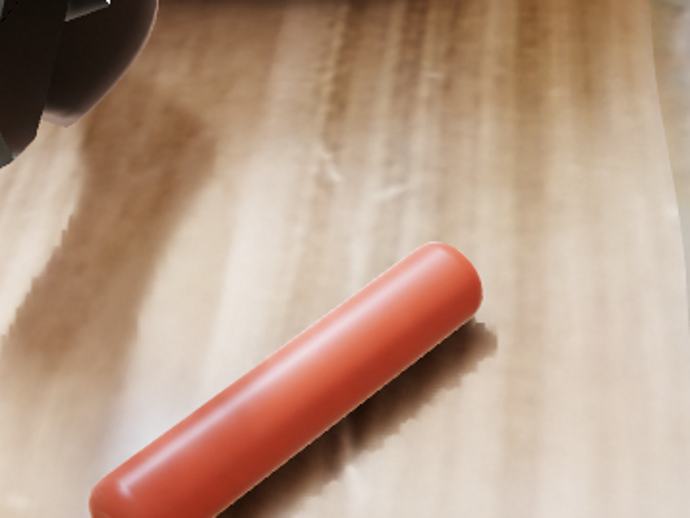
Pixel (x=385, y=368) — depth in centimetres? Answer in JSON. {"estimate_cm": 25.3}
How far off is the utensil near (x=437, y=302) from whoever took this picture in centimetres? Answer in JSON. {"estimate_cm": 25.9}
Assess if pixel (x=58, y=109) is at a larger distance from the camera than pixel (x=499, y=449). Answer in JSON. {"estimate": true}
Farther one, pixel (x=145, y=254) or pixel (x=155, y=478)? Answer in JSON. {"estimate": "pixel (x=145, y=254)"}
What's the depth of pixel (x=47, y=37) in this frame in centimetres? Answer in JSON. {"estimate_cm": 21.7}
